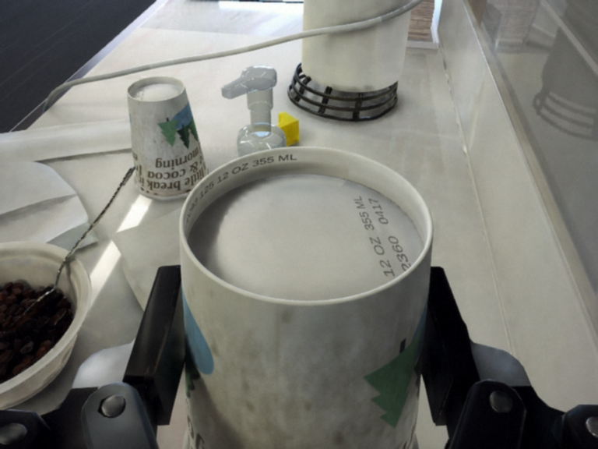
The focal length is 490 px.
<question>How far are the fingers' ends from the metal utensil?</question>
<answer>307mm</answer>
